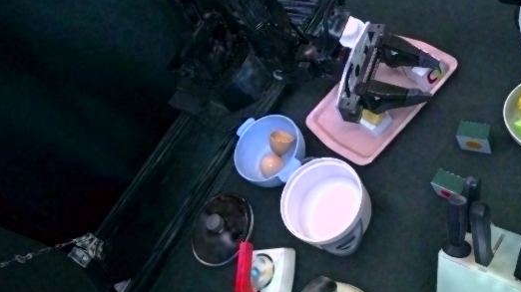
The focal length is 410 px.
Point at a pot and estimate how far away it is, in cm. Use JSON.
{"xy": [306, 203], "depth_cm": 60.7}
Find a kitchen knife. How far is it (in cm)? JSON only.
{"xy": [481, 207], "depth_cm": 32.6}
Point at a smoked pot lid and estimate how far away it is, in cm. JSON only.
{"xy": [222, 247], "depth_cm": 63.5}
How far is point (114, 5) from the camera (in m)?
0.820
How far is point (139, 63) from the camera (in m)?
0.862
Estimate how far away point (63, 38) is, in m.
0.744
